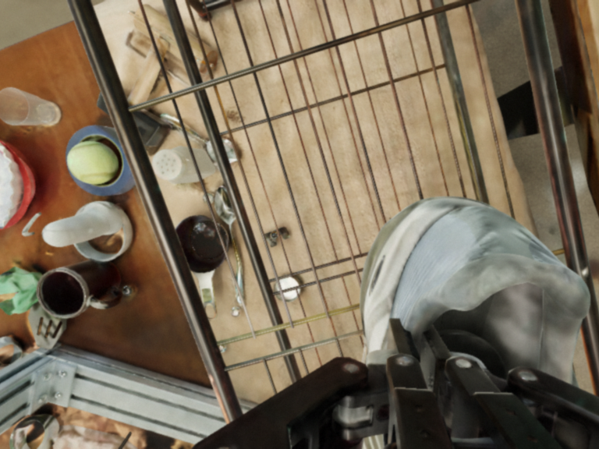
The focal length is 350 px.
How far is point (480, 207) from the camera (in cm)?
16.5
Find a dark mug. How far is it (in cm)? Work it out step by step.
Pixel: (90, 281)
Endpoints: (73, 264), (84, 310)
Apparent size = sqrt((84 - 73)^2 + (310 - 264)^2) = 47 px
Physical size: about 7.2 cm
Distance = focal length * physical size / apparent size = 350 * 7.2 / 47 = 53.6 cm
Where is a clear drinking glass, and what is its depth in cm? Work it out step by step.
Pixel: (21, 114)
Endpoints: (21, 125), (32, 94)
Apparent size = sqrt((32 - 21)^2 + (125 - 94)^2) = 33 px
Physical size: about 4.9 cm
Distance = focal length * physical size / apparent size = 350 * 4.9 / 33 = 52.0 cm
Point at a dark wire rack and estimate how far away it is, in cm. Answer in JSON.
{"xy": [196, 317], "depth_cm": 26.5}
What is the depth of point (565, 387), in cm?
10.7
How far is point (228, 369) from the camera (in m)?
0.28
